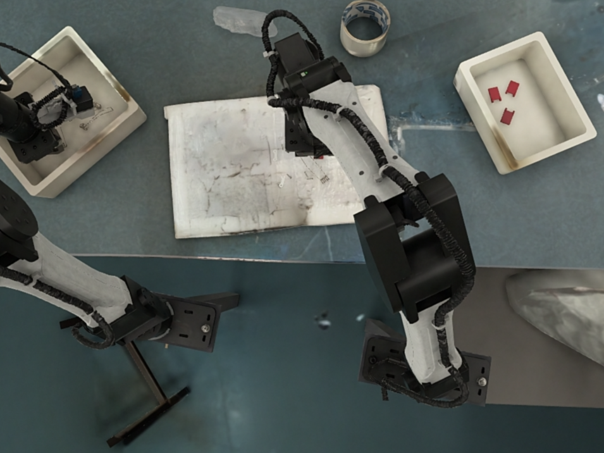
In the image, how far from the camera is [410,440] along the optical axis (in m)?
1.506

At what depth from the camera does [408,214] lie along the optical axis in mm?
454

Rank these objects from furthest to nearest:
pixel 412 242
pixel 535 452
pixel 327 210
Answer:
pixel 535 452, pixel 327 210, pixel 412 242

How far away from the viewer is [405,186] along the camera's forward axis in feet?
1.355

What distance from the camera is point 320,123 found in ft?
1.695

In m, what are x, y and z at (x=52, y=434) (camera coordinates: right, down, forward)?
(-0.811, 0.678, 1.538)

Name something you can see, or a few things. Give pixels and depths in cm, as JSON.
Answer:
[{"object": "white bin", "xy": [537, 72], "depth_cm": 83.9}, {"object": "small clear bag", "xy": [251, 18], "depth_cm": 86.2}]

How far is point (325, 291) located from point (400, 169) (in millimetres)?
1153

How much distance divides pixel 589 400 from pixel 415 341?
2.161ft

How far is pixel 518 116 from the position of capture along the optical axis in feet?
2.774

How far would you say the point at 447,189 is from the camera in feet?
1.375

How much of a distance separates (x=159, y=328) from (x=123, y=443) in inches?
40.15

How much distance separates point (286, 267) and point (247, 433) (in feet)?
1.782

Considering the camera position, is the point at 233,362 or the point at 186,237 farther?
the point at 233,362

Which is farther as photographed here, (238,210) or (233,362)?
(233,362)

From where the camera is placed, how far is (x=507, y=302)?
1.010 metres

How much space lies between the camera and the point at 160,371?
1552 millimetres

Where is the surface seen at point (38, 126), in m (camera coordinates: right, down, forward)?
(-0.405, -0.154, 0.720)
